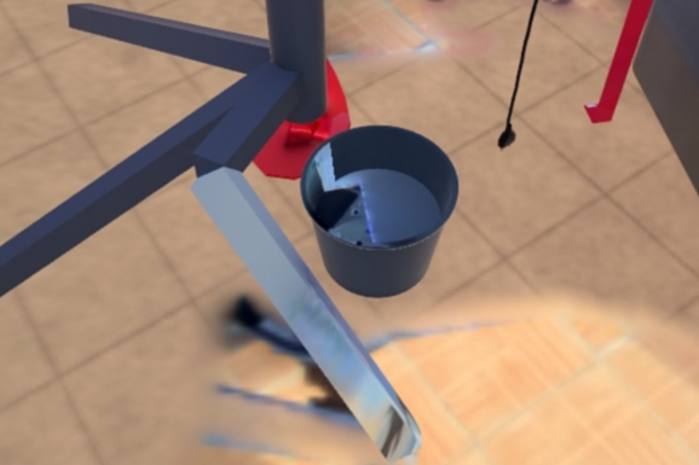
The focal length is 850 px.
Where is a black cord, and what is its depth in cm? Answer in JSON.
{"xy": [507, 134], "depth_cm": 149.4}
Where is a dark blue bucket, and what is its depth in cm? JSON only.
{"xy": [393, 185], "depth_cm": 175.2}
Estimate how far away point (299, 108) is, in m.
1.563
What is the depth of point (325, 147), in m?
1.684
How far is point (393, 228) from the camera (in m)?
1.683
